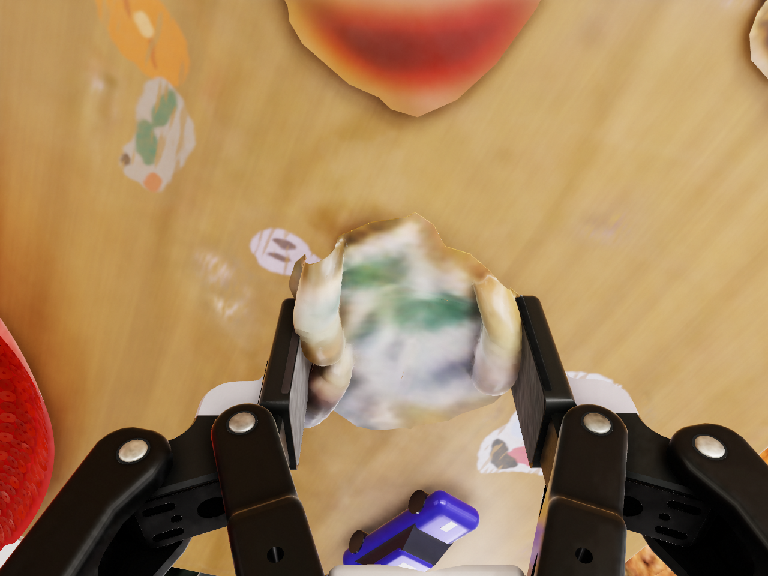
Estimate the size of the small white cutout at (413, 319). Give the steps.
True span ~ 5.1 cm
Endpoints: (295, 332), (518, 309)
Span in the image = sqrt((518 - 295)**2 + (332 - 309)**2) = 224 px
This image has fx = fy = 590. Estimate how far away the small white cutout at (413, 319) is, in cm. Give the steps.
Depth = focal length * true span / span in the image = 590 * 5.1 / 224 = 13.4 cm
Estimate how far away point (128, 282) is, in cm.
18.5
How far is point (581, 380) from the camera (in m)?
0.126
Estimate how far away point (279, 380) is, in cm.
12.3
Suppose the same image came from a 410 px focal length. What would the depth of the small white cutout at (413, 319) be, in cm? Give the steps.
Depth = focal length * true span / span in the image = 410 * 5.1 / 224 = 9.3 cm
